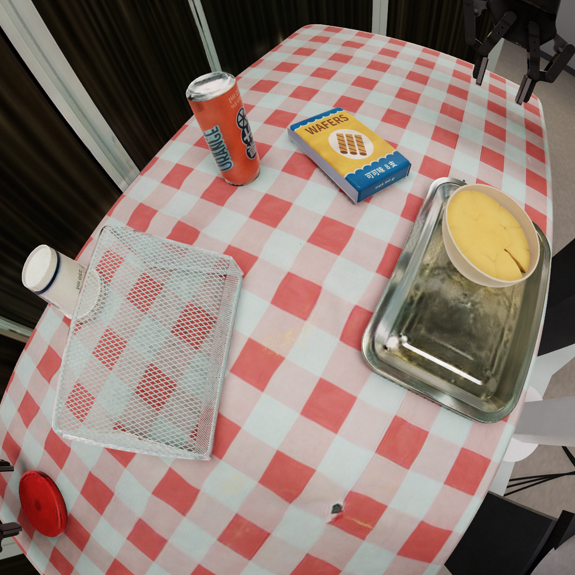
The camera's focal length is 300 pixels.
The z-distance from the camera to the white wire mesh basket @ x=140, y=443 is 24.9 cm.
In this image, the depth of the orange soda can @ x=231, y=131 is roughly 29.3 cm.
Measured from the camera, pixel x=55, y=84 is 26.5 cm away.
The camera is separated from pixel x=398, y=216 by 33.7 cm.
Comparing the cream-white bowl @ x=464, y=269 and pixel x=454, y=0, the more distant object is pixel x=454, y=0.
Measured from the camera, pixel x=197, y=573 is 21.0 cm away.
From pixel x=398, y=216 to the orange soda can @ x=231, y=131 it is 21.3 cm.
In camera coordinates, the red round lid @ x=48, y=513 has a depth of 22.4 cm.
